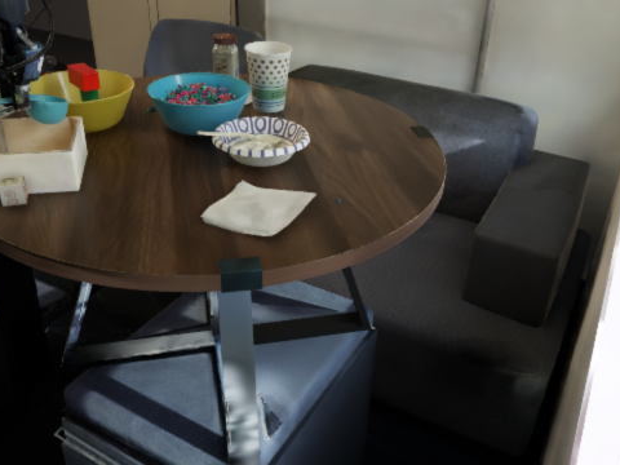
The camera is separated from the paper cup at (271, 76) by 117.3cm.
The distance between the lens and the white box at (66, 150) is 88.8cm.
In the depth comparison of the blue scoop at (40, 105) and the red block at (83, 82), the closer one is the blue scoop.
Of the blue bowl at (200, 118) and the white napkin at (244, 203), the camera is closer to the white napkin.
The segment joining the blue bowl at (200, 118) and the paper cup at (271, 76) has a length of 18.3cm.
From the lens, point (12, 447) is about 183.0cm away.
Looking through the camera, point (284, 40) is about 276.6cm away.
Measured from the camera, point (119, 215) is 86.7cm away.
